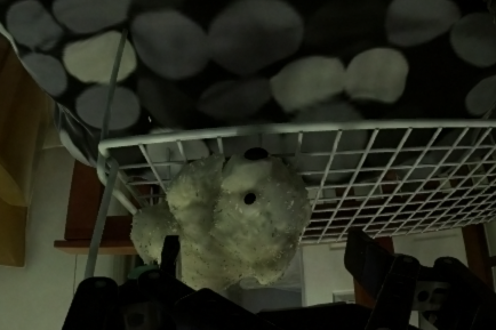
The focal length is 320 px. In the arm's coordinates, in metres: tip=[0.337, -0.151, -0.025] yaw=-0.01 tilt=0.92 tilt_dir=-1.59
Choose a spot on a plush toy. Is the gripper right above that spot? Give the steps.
Plush toy: pixel (252, 184)
Spot straight below the gripper: (259, 189)
Offset right in the picture ~ -0.004 m
Offset up in the picture ~ -0.002 m
Picture right, in the arm's axes = (cos(yaw), sin(yaw)) = (cos(-0.01), sin(-0.01)) = (1.000, -0.010)
Picture up, in the arm's axes = (-sin(yaw), cos(yaw)) = (0.010, 1.000)
Move = offset right * picture right + offset up * picture up = -0.004 * (1.000, -0.010) + (-0.002) * (0.010, 1.000) = (-0.004, -0.002) m
New position = tip + move = (0.337, -0.151) + (-0.004, -0.002) = (0.333, -0.153) m
Distance to move = sqrt((-0.004)**2 + (-0.002)**2) = 0.004 m
Lined up (within 0.02 m)? 0.004 < 0.02, so yes
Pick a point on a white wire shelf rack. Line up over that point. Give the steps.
White wire shelf rack: pixel (208, 133)
Spot straight below the gripper: (259, 189)
Offset right in the picture ~ -0.028 m
Offset up in the picture ~ -0.012 m (as if seen from straight overhead; perspective puts the point's pixel above the landing spot)
Picture right, in the arm's axes = (cos(yaw), sin(yaw)) = (cos(-0.01), sin(-0.01)) = (1.000, -0.010)
Picture up, in the arm's axes = (-sin(yaw), cos(yaw)) = (0.010, 1.000)
Move = offset right * picture right + offset up * picture up = -0.028 * (1.000, -0.010) + (-0.012) * (0.010, 1.000) = (-0.028, -0.012) m
New position = tip + move = (0.337, -0.151) + (-0.028, -0.012) = (0.309, -0.163) m
Distance to move = sqrt((-0.028)**2 + (-0.012)**2) = 0.030 m
Already lined up (within 0.02 m)? 0.030 >= 0.02, so no
